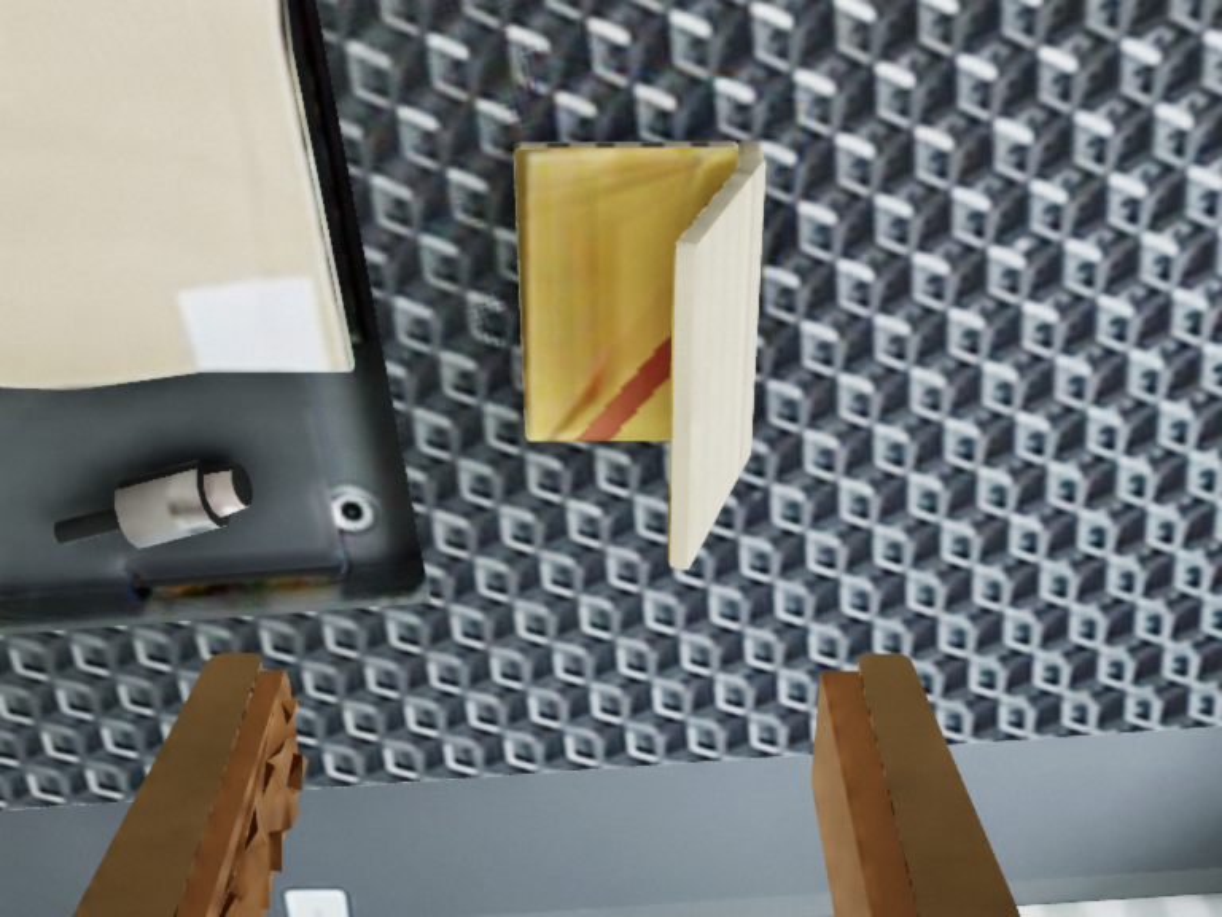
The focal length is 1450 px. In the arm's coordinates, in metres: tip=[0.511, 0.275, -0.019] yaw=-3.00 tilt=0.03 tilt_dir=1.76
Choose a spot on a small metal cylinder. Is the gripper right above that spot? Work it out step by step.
Small metal cylinder: pixel (207, 502)
Spot straight below the gripper: (575, 368)
Error right in the image: about -0.047 m
Error up in the image: about -0.021 m
Image right, in the arm's axes = (cos(yaw), sin(yaw)) = (cos(-3.00), sin(-3.00)) = (-0.990, -0.141)
Image up, in the arm's axes = (-sin(yaw), cos(yaw)) = (0.141, -0.990)
Move = error right * image right + error up * image up = -0.047 * (-0.990, -0.141) + (-0.021) * (0.141, -0.990) = (0.044, 0.027) m
Goal = tip + move = (0.511, 0.275) + (0.044, 0.027) = (0.555, 0.302) m
Distance to move = sqrt(0.044^2 + 0.027^2) = 0.052 m
Lined up (within 0.02 m)? 0.052 >= 0.02, so no
